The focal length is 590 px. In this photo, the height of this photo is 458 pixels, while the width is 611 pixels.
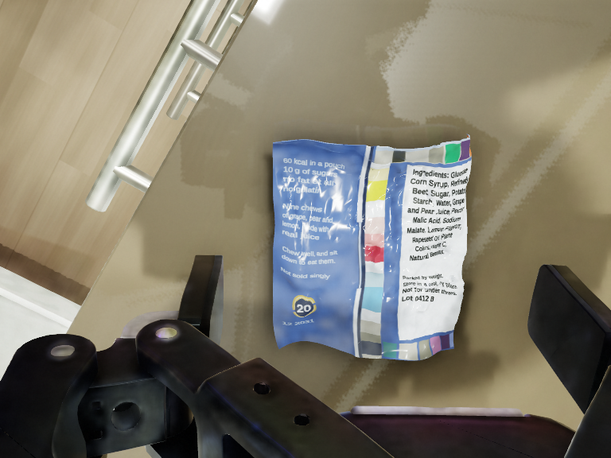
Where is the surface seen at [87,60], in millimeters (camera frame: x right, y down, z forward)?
(-387, -300, 1048)

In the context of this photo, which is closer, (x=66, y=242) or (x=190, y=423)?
(x=190, y=423)

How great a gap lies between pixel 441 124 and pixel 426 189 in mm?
21

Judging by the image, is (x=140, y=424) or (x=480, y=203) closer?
(x=140, y=424)

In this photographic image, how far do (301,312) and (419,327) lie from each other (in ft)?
0.132

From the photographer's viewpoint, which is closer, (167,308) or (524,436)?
(524,436)

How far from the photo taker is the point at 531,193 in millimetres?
195

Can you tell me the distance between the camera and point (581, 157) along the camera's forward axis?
0.190 metres

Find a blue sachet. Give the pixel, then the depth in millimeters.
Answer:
(351, 278), 192 millimeters

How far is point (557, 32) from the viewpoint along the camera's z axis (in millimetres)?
175

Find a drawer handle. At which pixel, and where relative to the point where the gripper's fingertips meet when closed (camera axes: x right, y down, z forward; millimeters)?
(171, 71), offset (-85, -89, 114)

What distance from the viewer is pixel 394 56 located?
0.579 ft

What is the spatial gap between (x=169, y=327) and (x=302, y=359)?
10.8 centimetres

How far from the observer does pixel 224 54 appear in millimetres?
175

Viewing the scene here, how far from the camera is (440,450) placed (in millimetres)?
91

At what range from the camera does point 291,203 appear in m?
0.185

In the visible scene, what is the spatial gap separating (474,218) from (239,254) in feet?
0.261

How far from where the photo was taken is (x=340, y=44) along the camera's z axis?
0.573ft

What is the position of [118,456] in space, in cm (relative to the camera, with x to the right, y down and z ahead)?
(-7.3, 8.9, 23.1)
